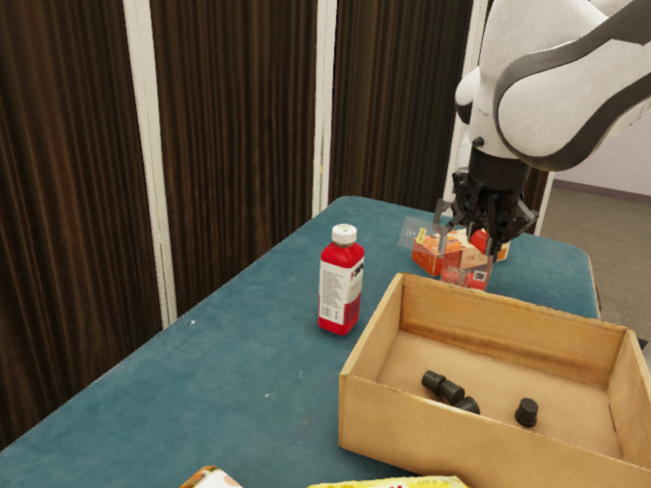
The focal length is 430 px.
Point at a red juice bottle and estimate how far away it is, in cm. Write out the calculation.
Location: (347, 291)
Edge pixels: (319, 286), (361, 289)
Size in the image = √((361 - 319)² + (289 - 286)²) = 42 px
Actual size ≈ 7.1 cm
Distance = focal length · actual size / size in the image = 430 · 7.1 / 42 = 72.7 cm
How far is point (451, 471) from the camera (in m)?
0.504
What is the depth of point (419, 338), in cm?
74.4
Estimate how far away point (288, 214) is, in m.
1.446
